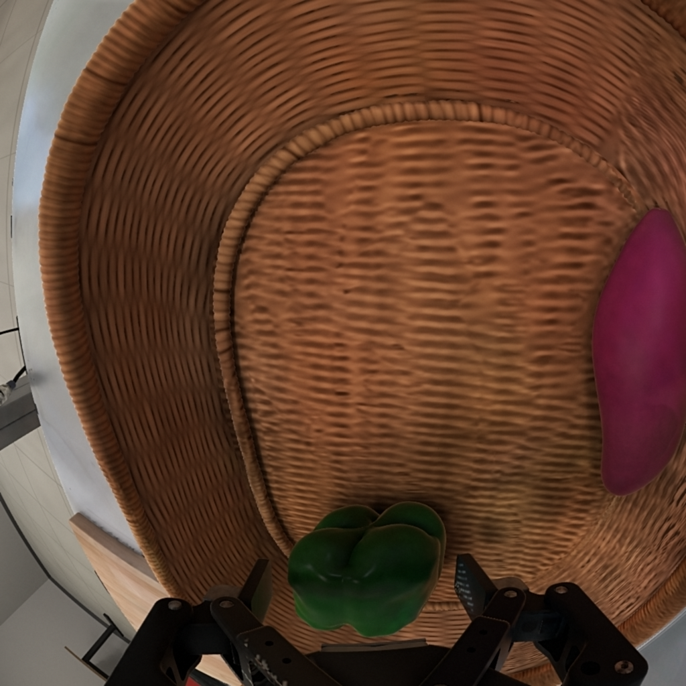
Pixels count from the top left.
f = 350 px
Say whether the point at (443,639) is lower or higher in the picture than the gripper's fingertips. In the picture, the point at (443,639) appears lower than the gripper's fingertips.
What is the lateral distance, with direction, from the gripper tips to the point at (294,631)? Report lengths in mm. The left/right gap between the gripper fingers and the point at (294,631) measures 41 mm to the left.
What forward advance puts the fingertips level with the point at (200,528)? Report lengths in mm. Along the gripper's pointing direction, the point at (200,528) lies ahead of the fingertips by 11 mm.
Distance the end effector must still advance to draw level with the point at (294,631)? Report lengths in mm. Looking down the gripper's axis, the fingertips are behind the point at (294,631) by 32 mm.
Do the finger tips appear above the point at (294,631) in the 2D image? Yes.
